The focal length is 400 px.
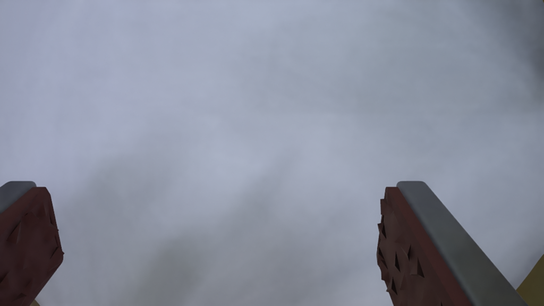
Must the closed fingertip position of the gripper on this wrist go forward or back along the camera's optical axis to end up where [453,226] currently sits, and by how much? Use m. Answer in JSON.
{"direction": "back", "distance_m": 0.017}

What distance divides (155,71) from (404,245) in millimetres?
147

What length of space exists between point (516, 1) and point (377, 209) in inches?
4.53

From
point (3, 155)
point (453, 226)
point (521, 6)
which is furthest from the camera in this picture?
point (521, 6)

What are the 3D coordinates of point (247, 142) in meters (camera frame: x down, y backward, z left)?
(-0.005, -0.179, 0.011)

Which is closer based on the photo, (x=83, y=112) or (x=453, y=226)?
(x=453, y=226)

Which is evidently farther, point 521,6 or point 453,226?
point 521,6

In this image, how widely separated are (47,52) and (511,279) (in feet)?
0.775

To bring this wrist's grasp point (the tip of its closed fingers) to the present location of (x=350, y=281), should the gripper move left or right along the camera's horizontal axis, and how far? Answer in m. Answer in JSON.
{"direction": "right", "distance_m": 0.044}

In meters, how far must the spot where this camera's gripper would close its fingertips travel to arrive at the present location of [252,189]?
0.096

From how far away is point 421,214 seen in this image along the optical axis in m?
0.063

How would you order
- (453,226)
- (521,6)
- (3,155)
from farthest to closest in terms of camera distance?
(521,6)
(3,155)
(453,226)

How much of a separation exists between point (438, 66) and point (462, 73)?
11mm

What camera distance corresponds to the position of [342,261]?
171 millimetres

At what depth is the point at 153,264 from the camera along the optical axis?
0.157 metres

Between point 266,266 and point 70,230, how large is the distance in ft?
0.259

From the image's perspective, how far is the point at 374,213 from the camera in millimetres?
176

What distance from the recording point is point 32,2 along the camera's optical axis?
182 mm

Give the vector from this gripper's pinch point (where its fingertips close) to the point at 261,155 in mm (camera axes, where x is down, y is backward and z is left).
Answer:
(-12, -101, -6)

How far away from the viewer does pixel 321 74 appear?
18.3 cm

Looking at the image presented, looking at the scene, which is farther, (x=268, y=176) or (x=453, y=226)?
(x=268, y=176)

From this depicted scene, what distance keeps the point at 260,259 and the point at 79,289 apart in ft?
0.231

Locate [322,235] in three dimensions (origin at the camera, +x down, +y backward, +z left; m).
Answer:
(0.035, -0.171, -0.022)

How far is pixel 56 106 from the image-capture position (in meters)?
0.169

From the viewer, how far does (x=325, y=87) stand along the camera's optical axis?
0.183 metres

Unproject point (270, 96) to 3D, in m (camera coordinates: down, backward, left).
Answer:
(-0.025, -0.183, 0.001)

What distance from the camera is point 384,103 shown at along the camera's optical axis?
182 millimetres
